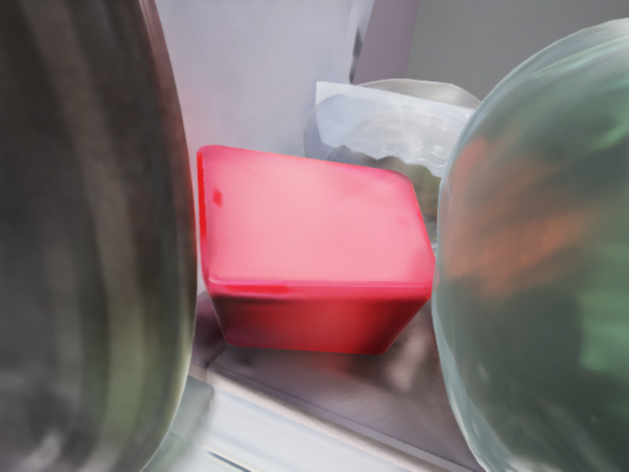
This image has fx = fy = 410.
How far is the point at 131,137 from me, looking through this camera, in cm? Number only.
13.4
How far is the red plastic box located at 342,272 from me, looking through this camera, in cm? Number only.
17.2
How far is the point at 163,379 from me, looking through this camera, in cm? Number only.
17.6
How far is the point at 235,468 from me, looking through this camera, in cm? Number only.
22.7
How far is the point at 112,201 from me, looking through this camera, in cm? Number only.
14.1
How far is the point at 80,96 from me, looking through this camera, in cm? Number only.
13.0
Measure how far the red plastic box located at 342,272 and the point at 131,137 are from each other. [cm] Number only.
9.3
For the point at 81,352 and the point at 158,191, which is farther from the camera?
point at 81,352
